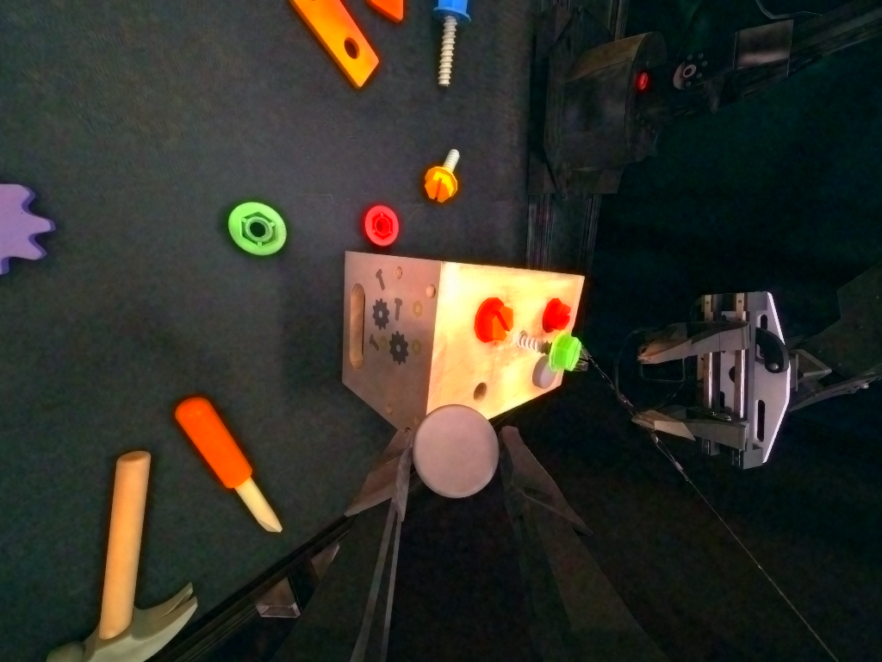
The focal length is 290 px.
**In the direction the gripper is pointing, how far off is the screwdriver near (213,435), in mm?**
48 millimetres

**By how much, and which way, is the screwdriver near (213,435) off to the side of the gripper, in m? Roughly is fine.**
Left 0.17 metres

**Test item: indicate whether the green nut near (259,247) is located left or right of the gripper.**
Left

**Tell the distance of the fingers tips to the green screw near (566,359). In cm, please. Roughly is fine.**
13 centimetres

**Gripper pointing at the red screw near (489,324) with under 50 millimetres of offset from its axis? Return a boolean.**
True

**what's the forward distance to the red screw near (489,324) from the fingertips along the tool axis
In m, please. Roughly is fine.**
0.09 metres

